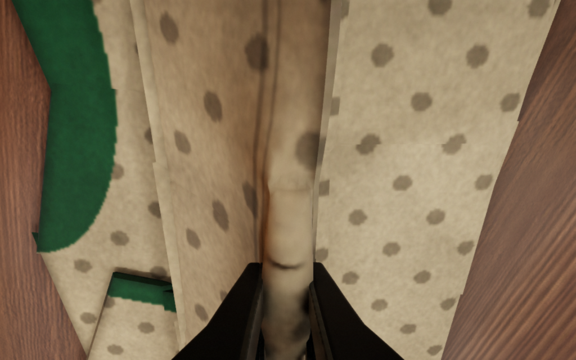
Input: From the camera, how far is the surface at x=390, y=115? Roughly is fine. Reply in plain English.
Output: The surface at x=390, y=115 has a depth from the camera of 17 cm.
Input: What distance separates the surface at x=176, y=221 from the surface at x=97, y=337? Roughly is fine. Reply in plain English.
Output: The actual distance between the surface at x=176, y=221 and the surface at x=97, y=337 is close to 11 cm.
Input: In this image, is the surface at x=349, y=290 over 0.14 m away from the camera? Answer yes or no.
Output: yes
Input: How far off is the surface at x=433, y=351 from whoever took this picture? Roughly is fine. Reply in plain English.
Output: Measured from the camera, the surface at x=433, y=351 is 25 cm away.
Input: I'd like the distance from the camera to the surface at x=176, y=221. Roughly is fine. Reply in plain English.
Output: The surface at x=176, y=221 has a depth from the camera of 17 cm.
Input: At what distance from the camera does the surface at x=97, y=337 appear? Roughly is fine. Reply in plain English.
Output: The surface at x=97, y=337 lies at roughly 23 cm from the camera.
